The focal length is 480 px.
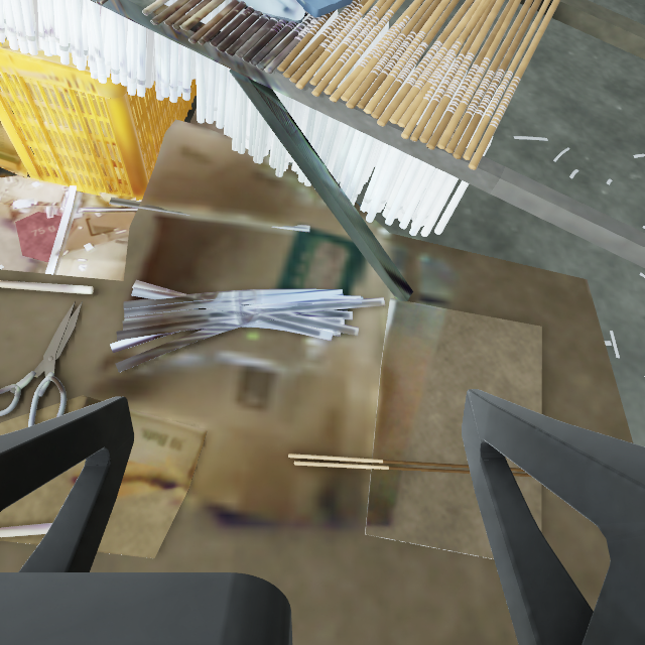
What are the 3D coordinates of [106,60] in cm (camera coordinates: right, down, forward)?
(-35.2, -42.6, 78.7)

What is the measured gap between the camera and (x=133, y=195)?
1.191 meters

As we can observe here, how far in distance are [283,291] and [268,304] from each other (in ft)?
0.108

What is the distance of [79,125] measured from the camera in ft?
3.414

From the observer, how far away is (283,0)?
61.4cm

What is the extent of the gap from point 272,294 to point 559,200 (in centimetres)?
41.7

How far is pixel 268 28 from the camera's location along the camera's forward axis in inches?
23.62

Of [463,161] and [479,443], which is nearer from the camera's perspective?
[479,443]

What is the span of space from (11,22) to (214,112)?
0.347 metres

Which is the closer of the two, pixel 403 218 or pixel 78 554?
pixel 78 554

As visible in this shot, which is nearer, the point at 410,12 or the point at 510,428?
the point at 510,428

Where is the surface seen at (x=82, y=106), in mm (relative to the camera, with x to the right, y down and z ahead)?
(-496, -446, 996)

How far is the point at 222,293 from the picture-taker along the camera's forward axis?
74.6cm

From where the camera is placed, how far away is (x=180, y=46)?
77.7 centimetres

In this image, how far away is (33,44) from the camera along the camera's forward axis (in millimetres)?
787

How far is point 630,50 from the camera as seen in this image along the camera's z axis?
758mm

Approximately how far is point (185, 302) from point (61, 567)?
0.651 metres
